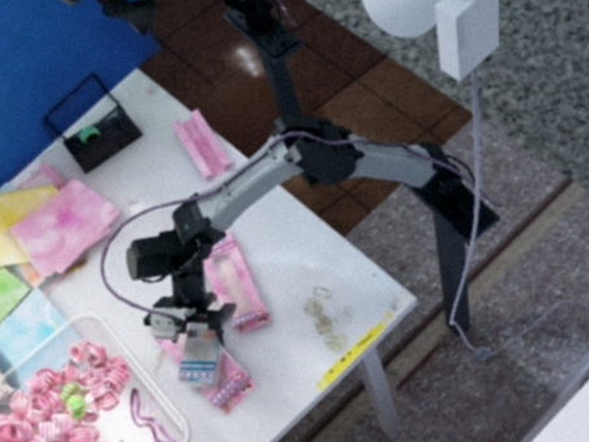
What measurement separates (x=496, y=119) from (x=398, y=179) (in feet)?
3.594

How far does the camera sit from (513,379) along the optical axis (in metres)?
2.175

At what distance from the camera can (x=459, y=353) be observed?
223.4cm

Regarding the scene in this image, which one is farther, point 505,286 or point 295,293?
point 505,286

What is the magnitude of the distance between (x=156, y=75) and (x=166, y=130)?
1.010m

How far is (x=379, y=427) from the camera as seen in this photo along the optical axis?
2182 mm

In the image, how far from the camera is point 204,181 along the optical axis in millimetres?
1849

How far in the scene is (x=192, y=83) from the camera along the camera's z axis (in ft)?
9.330

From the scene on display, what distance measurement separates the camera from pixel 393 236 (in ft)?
7.977

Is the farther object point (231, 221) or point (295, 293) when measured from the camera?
point (295, 293)

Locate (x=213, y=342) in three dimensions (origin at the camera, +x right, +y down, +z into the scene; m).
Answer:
(-0.146, 0.218, 1.609)

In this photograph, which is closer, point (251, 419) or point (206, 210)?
point (206, 210)

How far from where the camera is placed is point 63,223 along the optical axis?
5.987 feet

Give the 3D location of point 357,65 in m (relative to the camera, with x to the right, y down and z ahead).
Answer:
(0.196, -0.483, 2.749)

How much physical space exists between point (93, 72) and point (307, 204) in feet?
2.636

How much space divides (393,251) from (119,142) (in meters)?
0.852

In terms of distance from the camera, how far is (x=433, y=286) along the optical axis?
233.6cm

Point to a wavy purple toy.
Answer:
(172,440)
